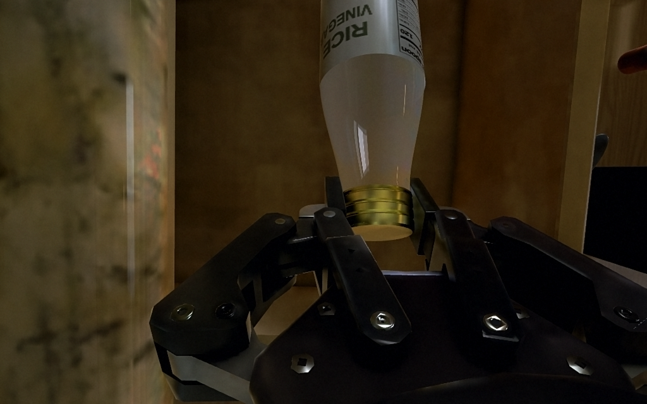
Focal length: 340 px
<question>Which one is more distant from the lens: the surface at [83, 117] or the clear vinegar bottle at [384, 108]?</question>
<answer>the clear vinegar bottle at [384, 108]</answer>
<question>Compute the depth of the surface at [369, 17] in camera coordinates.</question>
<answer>6.3 inches</answer>
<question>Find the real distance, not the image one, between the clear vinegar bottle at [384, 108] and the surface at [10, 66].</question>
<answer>5.0 inches</answer>
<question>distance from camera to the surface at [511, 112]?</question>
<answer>7.4 inches</answer>
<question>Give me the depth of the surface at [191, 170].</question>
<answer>10.4 inches</answer>
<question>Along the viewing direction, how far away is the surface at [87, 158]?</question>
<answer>3.9 inches</answer>
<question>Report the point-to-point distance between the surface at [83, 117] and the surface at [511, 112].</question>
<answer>7.7 inches</answer>
